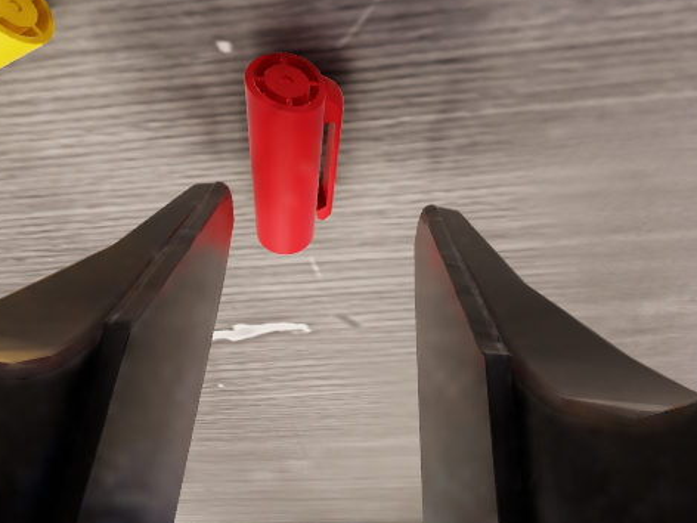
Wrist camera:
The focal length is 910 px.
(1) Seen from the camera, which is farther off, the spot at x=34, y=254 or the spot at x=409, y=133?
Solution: the spot at x=34, y=254
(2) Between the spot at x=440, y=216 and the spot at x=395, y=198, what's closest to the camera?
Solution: the spot at x=440, y=216
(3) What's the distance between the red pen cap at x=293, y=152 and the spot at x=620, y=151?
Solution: 5.7 centimetres
